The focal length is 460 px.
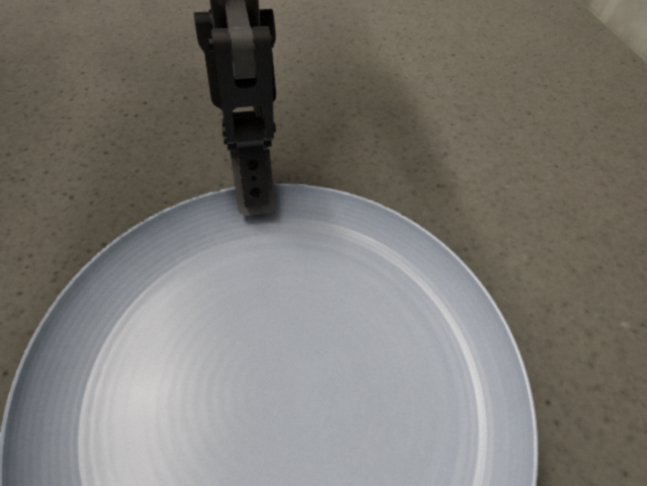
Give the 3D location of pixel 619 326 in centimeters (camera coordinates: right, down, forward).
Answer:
(18.1, 5.1, 27.9)

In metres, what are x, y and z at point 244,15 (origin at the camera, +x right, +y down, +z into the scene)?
(-0.035, -0.100, 0.201)

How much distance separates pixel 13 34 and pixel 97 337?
365 mm

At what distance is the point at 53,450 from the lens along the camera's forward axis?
0.201m

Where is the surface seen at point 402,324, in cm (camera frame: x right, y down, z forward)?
(4.4, 4.5, 25.2)

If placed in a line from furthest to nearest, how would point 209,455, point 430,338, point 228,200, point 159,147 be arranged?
point 159,147, point 228,200, point 430,338, point 209,455

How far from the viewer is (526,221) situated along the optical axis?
0.325 m

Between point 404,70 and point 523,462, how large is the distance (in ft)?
1.127

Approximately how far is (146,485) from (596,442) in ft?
0.734

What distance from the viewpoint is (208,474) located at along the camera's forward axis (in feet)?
0.669

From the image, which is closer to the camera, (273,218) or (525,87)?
(273,218)

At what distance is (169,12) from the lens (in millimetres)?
471

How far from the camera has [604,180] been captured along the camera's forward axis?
353 millimetres

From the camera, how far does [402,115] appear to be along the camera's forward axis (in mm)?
389

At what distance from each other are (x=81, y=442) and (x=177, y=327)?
66mm

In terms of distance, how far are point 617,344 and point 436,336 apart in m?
0.116

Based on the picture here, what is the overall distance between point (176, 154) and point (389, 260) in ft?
0.616

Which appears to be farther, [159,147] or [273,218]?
[159,147]

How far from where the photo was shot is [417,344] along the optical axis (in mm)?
246

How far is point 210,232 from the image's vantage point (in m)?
0.272

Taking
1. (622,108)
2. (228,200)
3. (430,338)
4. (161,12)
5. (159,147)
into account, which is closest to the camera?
(430,338)

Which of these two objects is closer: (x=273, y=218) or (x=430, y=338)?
(x=430, y=338)

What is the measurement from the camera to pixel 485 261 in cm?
30.3
